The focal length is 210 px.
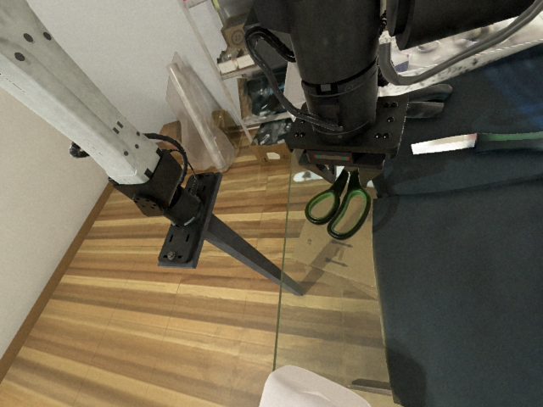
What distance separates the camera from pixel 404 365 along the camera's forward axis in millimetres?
214

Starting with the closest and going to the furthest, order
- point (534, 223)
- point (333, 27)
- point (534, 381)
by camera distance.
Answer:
1. point (333, 27)
2. point (534, 381)
3. point (534, 223)

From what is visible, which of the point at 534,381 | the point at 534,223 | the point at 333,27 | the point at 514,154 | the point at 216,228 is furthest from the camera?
the point at 216,228

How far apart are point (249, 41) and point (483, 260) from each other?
312 mm

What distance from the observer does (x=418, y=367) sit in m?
0.21

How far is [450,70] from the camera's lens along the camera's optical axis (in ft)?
1.17

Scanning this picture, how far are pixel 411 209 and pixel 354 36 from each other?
9.20 inches

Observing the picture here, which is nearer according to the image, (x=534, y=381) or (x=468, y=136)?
(x=534, y=381)

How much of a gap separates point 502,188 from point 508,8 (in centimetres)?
23.8

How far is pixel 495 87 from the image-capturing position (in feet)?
1.05

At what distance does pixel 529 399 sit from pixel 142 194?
0.46 metres

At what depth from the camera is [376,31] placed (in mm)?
131

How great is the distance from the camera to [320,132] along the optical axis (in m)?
0.19

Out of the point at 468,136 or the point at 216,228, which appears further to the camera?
the point at 216,228

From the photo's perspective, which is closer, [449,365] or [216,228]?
[449,365]

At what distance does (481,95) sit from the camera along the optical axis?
0.32m

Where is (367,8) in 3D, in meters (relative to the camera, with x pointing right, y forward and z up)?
(0.053, 0.116, 0.107)

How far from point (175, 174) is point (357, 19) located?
0.988 ft

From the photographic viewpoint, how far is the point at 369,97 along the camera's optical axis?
6.36 inches

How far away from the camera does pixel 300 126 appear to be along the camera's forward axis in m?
0.22

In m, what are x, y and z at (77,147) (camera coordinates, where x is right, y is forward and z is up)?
(-0.246, 0.269, 0.071)

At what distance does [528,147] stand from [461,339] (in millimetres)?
240

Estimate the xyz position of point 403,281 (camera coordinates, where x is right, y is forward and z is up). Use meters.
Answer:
(0.152, 0.244, -0.090)
